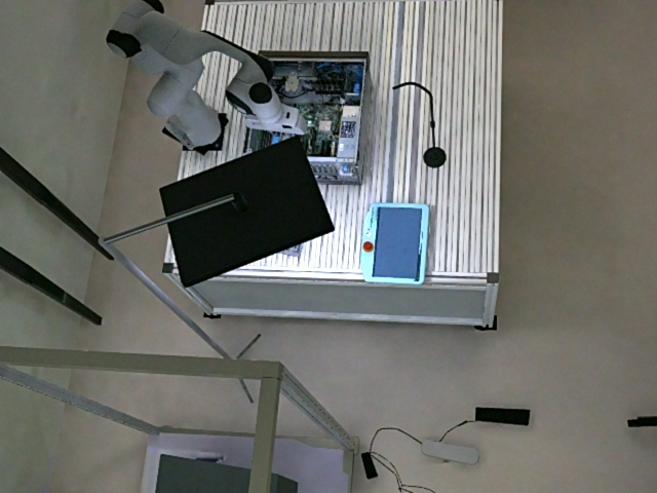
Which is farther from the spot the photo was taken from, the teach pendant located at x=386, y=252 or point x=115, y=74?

point x=115, y=74

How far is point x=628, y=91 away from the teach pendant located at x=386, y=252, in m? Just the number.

1.61

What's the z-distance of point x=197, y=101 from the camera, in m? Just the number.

2.95

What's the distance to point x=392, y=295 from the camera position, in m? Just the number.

3.12

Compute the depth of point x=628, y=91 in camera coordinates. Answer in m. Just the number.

3.74

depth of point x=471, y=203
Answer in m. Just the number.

2.95

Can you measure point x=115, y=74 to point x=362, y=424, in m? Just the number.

2.08

